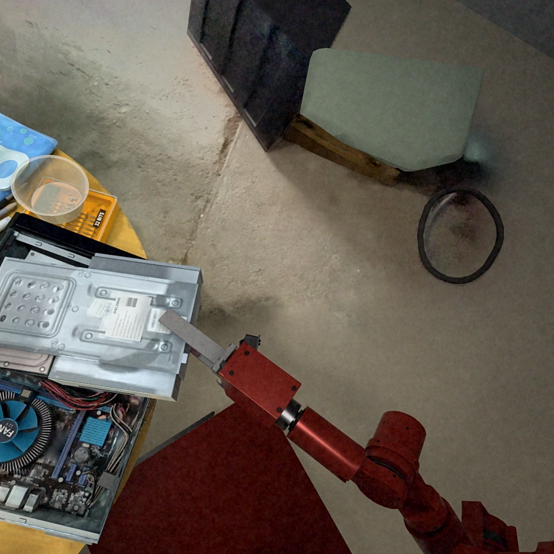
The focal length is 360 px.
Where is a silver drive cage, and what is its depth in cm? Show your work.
Position in the image: (25, 305)
Edge pixels: (71, 386), (91, 259)
Span in the image = √((91 - 71)² + (386 - 259)²) = 129 px
Actual span ≈ 16.4 cm
Depth = focal length · actual span / span in the image = 360 · 16.4 / 129 = 45.8 cm
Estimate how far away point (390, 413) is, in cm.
44.5
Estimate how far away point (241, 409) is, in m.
1.060
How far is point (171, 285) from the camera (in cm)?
46.5
